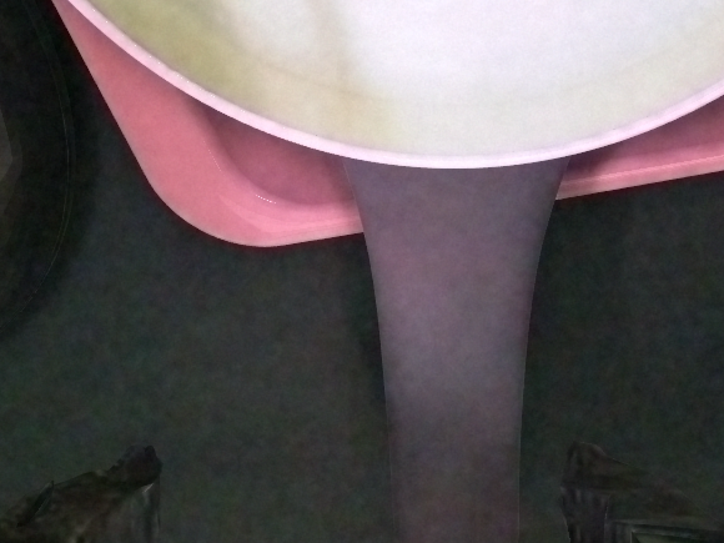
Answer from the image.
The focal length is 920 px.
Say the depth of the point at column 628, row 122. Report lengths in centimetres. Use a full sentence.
The camera's distance to the point at column 628, row 122 comes out to 11.1 cm.
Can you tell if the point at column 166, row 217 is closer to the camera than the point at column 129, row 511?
No.
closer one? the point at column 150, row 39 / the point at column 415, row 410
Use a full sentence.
Looking at the point at column 150, row 39 and the point at column 415, row 410, the camera sits closer to the point at column 150, row 39.
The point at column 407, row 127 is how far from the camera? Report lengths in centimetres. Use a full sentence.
By my estimate, the point at column 407, row 127 is 12.0 cm from the camera.
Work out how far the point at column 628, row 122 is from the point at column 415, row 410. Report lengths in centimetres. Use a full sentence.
From the point at column 628, row 122 to the point at column 415, row 410 it is 5.1 cm.
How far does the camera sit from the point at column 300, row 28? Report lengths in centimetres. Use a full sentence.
The distance from the camera to the point at column 300, row 28 is 12.9 cm.
